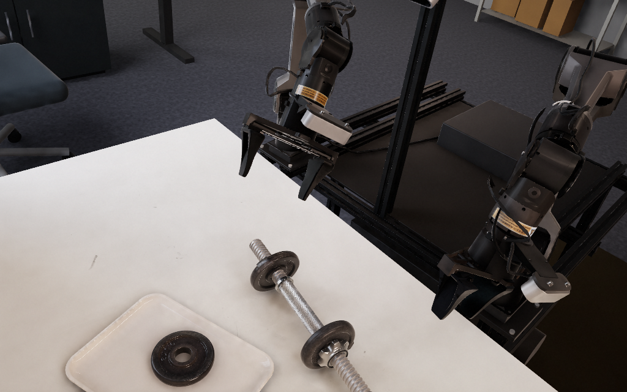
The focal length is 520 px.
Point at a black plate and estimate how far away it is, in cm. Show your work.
Location: (165, 362)
Edge pixels: (150, 358), (214, 358)
Apparent span = 214 - 150 = 64 px
Actual span: about 9.3 cm
Depth = focal length * actual span / apparent span = 520 * 9.3 / 64 = 75.6 cm
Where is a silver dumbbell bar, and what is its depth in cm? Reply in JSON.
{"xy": [283, 285], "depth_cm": 87.2}
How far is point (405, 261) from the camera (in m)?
1.37
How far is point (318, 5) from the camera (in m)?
0.85
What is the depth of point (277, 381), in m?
0.79
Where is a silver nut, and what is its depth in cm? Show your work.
Location: (335, 346)
Edge pixels: (319, 365), (348, 341)
Apparent span = sqrt((348 - 319)^2 + (365 - 341)^2) = 38 px
Actual span: about 5.5 cm
Depth = focal length * actual span / apparent span = 520 * 5.5 / 38 = 75.3 cm
